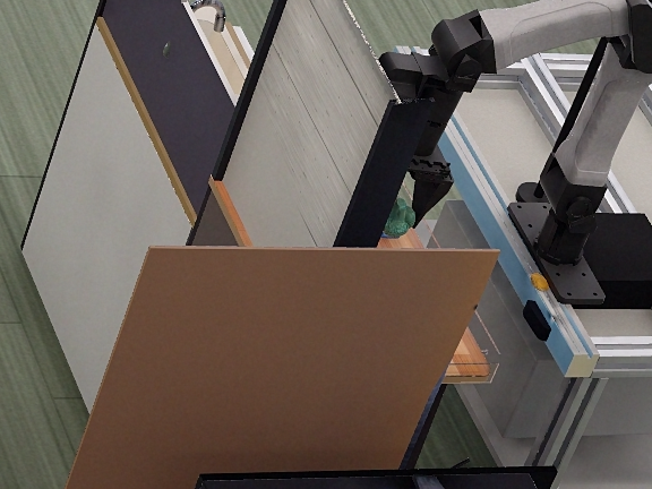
**Question:** How far into the scene is the spot at pixel (491, 109), counting from the camera?
**Answer:** 4.9 m

**Question:** I wonder if the spot at pixel (46, 101) is further away from the camera than the spot at pixel (610, 214).
**Answer:** Yep

**Question:** depth of the spot at pixel (9, 58)
**Answer:** 5.5 m

